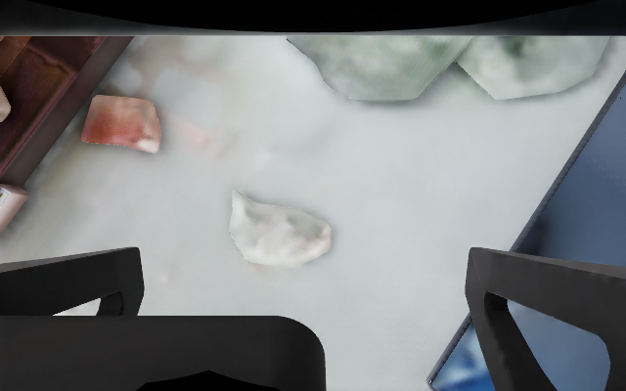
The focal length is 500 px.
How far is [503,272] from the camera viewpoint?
0.11 metres

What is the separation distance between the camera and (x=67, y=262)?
0.319ft

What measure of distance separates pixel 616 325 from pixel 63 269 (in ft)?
0.31

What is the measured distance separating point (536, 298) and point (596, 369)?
0.22 metres

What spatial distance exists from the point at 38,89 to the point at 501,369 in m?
0.23

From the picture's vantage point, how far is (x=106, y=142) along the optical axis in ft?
0.84

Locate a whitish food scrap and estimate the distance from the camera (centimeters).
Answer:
[278,238], 26.2 centimeters

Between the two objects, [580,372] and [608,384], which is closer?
[608,384]

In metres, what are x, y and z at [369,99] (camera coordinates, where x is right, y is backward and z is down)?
(0.030, -0.266, -0.052)

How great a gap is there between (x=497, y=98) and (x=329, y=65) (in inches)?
3.74

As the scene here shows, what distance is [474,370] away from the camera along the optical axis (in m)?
0.27

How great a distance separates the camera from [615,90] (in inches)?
11.01

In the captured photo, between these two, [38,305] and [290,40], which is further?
[290,40]

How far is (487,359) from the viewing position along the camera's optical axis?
0.12 metres

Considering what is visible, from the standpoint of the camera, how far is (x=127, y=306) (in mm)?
125

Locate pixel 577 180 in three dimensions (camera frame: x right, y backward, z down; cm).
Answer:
(14.6, -27.4, -0.8)

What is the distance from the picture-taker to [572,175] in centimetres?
27.3

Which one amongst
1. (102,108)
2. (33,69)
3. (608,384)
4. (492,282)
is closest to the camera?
(608,384)
